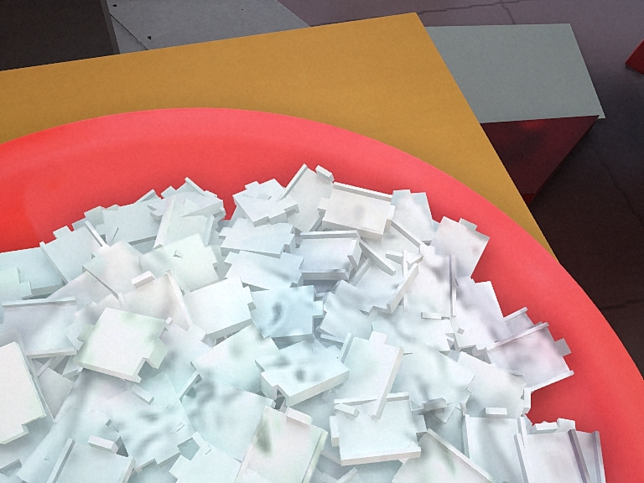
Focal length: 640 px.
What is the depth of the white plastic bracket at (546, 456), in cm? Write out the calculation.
Real size ≈ 1.4 cm
Edges: (520, 463), (580, 449)
Size in the image = sqrt((580 - 520)^2 + (463 - 449)^2) = 62 px
Distance from the camera = focal length * real size / size in the image = 640 * 1.4 / 62 = 14.5 cm
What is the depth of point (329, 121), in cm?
23.7
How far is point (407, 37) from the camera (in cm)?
26.6
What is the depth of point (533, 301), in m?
0.178
